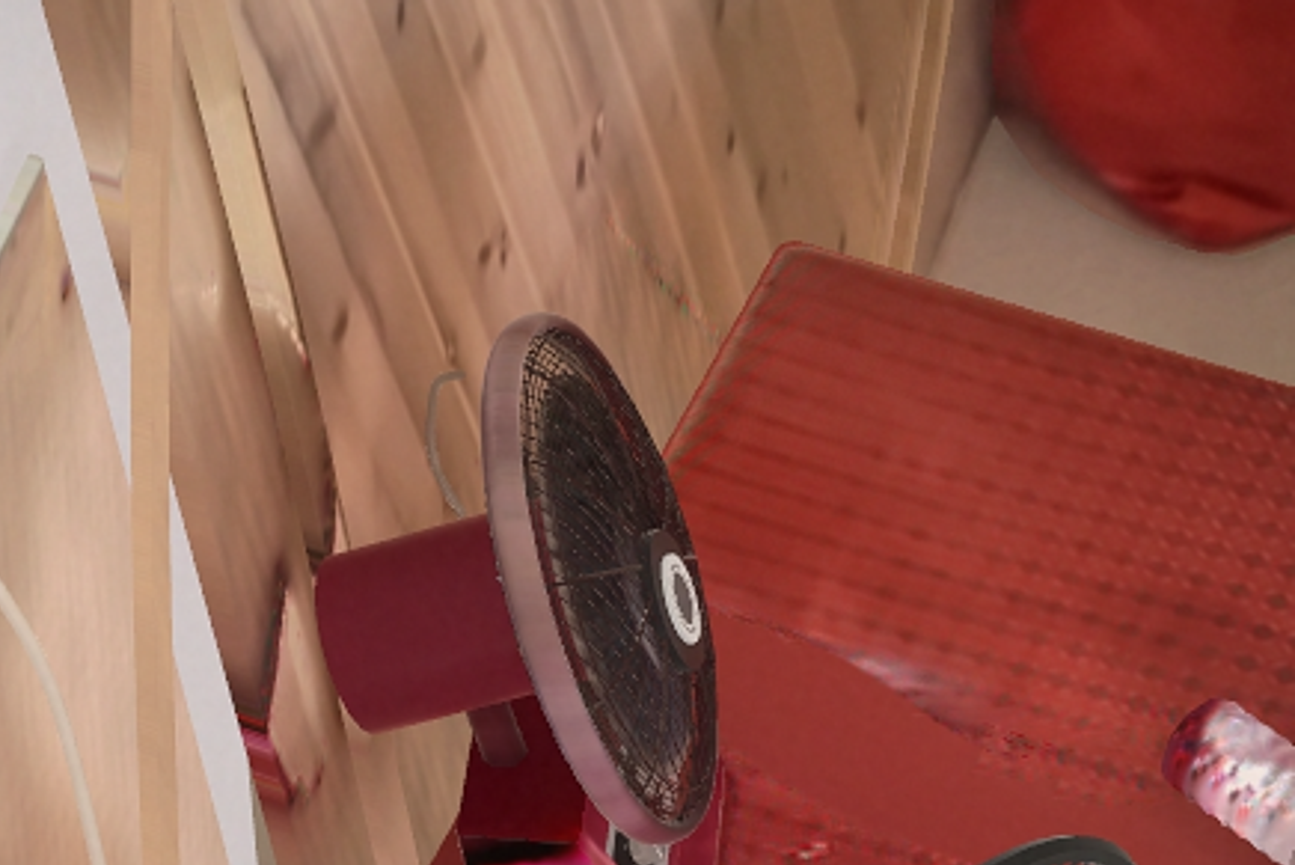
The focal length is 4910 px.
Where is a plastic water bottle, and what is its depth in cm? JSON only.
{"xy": [1225, 777], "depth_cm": 284.5}
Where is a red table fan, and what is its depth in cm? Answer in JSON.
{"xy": [467, 607], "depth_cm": 265.7}
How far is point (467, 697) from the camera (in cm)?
268.6
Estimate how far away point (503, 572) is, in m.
2.549
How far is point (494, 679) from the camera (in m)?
2.671
